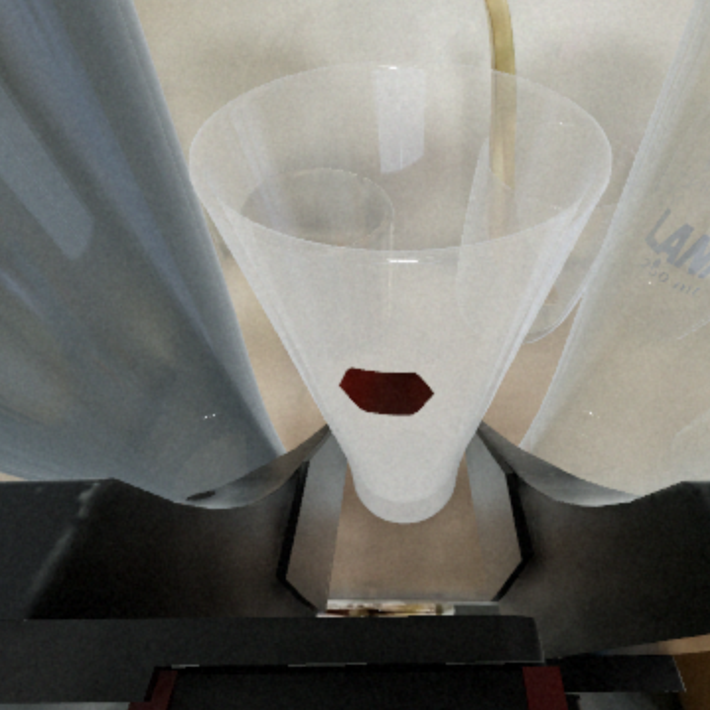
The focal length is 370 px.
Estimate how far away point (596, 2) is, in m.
0.156
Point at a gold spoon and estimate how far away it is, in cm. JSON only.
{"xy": [503, 38], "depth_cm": 11.7}
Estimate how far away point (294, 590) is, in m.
0.087
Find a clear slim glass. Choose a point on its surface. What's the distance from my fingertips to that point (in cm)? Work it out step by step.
Where the fingertips would meet: at (404, 416), depth ~ 14.4 cm
Clear slim glass: at (352, 200), depth ~ 8.9 cm
Forward = object depth - fingertip depth = 8.9 - 14.4 = -5.5 cm
Right of the fingertips ~ -1.2 cm
Down from the fingertips ~ -5.4 cm
Straight-line distance = sqrt(forward**2 + right**2 + down**2) = sqrt((-5.5)**2 + (-1.2)**2 + (-5.4)**2) = 7.8 cm
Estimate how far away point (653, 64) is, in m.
0.173
